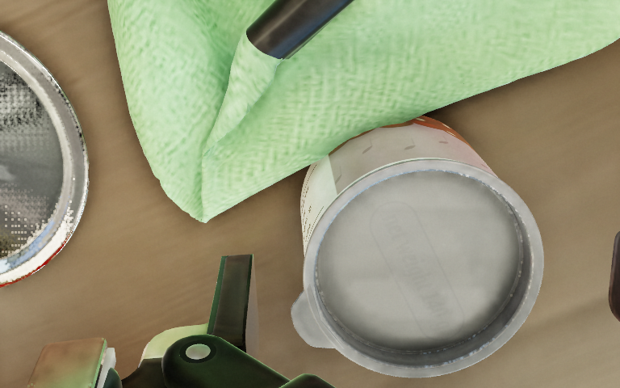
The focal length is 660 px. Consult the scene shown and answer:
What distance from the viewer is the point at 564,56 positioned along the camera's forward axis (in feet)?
0.635

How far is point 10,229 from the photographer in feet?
0.751

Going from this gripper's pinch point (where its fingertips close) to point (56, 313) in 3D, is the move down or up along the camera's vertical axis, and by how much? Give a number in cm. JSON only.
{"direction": "down", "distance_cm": 2.8}

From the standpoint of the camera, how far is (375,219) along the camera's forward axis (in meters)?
0.181

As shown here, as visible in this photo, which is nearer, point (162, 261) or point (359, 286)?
point (359, 286)

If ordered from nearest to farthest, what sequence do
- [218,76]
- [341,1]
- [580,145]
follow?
[341,1]
[218,76]
[580,145]

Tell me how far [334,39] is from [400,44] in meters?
0.019

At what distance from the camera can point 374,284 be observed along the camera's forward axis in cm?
18.8

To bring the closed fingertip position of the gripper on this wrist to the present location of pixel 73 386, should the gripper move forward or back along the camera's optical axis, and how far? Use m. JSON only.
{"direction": "back", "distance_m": 0.074}

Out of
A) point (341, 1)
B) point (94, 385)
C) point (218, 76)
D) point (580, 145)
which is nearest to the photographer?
point (94, 385)

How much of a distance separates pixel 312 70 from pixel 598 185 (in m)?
0.111

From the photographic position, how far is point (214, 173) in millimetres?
215

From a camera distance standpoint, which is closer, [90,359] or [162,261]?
[90,359]

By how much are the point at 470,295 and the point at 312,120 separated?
0.070 m

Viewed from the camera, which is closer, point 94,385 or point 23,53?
point 94,385

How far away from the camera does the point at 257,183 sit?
21.4 cm

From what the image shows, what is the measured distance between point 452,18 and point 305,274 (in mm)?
82

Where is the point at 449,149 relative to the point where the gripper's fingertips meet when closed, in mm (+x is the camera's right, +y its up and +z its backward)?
(9, 28, -13)

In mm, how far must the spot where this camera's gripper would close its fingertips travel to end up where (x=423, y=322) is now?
31

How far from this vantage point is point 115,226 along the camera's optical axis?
0.232 m

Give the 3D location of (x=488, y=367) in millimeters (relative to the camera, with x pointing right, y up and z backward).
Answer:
(69, -67, -255)

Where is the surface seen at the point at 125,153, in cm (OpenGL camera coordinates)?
(-6.2, 1.3, -22.3)

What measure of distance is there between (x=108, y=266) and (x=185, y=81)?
0.252 ft

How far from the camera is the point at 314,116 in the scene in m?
0.204

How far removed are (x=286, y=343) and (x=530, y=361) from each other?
0.310 feet

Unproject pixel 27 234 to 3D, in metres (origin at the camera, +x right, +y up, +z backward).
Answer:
(-0.098, -0.014, -0.230)

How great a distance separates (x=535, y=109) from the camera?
222 mm
